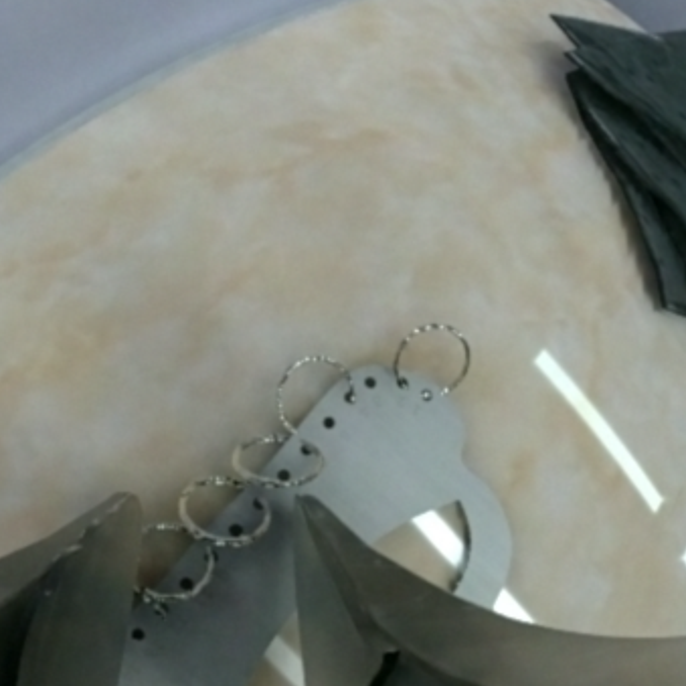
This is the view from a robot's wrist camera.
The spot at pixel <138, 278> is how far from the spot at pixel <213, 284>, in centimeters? ~2.5 centimeters
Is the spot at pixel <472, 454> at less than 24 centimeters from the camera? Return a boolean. true
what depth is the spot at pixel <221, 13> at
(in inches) ~9.1 inches
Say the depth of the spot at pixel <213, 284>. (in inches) ~5.9 inches
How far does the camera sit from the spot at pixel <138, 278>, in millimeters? ~147 millimeters
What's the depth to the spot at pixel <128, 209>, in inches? ~6.1 inches
